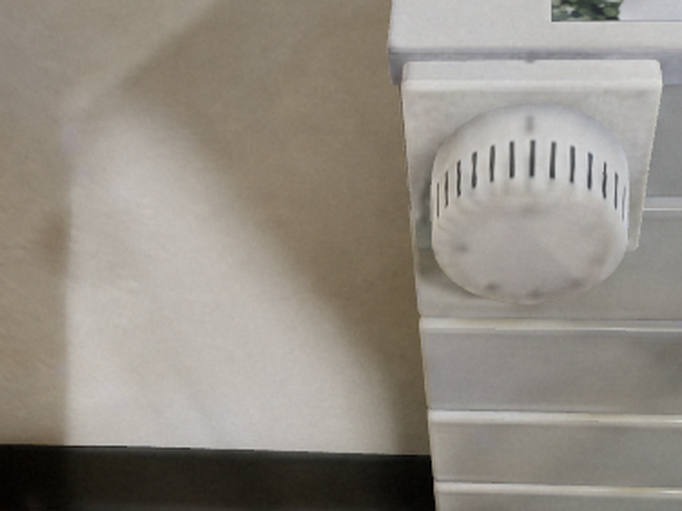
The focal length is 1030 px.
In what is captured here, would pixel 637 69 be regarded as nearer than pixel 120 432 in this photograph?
Yes

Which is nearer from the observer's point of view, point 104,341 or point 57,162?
point 57,162

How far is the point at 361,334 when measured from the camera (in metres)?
0.660

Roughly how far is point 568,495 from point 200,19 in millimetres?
301

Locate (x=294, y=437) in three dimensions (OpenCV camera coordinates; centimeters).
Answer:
(-3.4, 13.6, 77.3)

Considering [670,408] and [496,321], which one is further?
[670,408]

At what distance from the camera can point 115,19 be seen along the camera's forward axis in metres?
0.482

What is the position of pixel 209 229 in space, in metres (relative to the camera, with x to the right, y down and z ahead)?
(-0.074, -0.015, 0.593)

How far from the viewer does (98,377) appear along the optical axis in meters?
0.732

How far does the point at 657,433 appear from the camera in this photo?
0.474m

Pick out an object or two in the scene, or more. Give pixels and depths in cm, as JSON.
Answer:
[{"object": "radiator thermostat knob", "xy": [503, 218], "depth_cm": 30.1}]

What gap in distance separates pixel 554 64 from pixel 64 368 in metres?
0.507

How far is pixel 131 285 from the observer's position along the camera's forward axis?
2.108ft

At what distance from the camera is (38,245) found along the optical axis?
2.034ft

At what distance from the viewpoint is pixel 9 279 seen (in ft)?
2.131

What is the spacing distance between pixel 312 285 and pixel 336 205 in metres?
0.075

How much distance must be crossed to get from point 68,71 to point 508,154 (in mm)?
284

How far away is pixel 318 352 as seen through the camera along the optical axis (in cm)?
68.1
